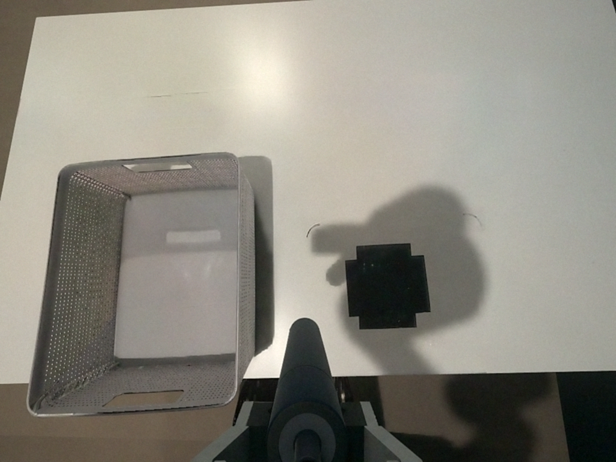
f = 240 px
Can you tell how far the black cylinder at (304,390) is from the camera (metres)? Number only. 0.11
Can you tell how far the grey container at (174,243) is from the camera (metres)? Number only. 0.47
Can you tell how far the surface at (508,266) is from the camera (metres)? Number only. 0.45
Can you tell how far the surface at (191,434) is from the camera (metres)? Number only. 1.10
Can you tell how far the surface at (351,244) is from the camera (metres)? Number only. 0.47
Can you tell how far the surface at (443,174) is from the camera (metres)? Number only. 0.48
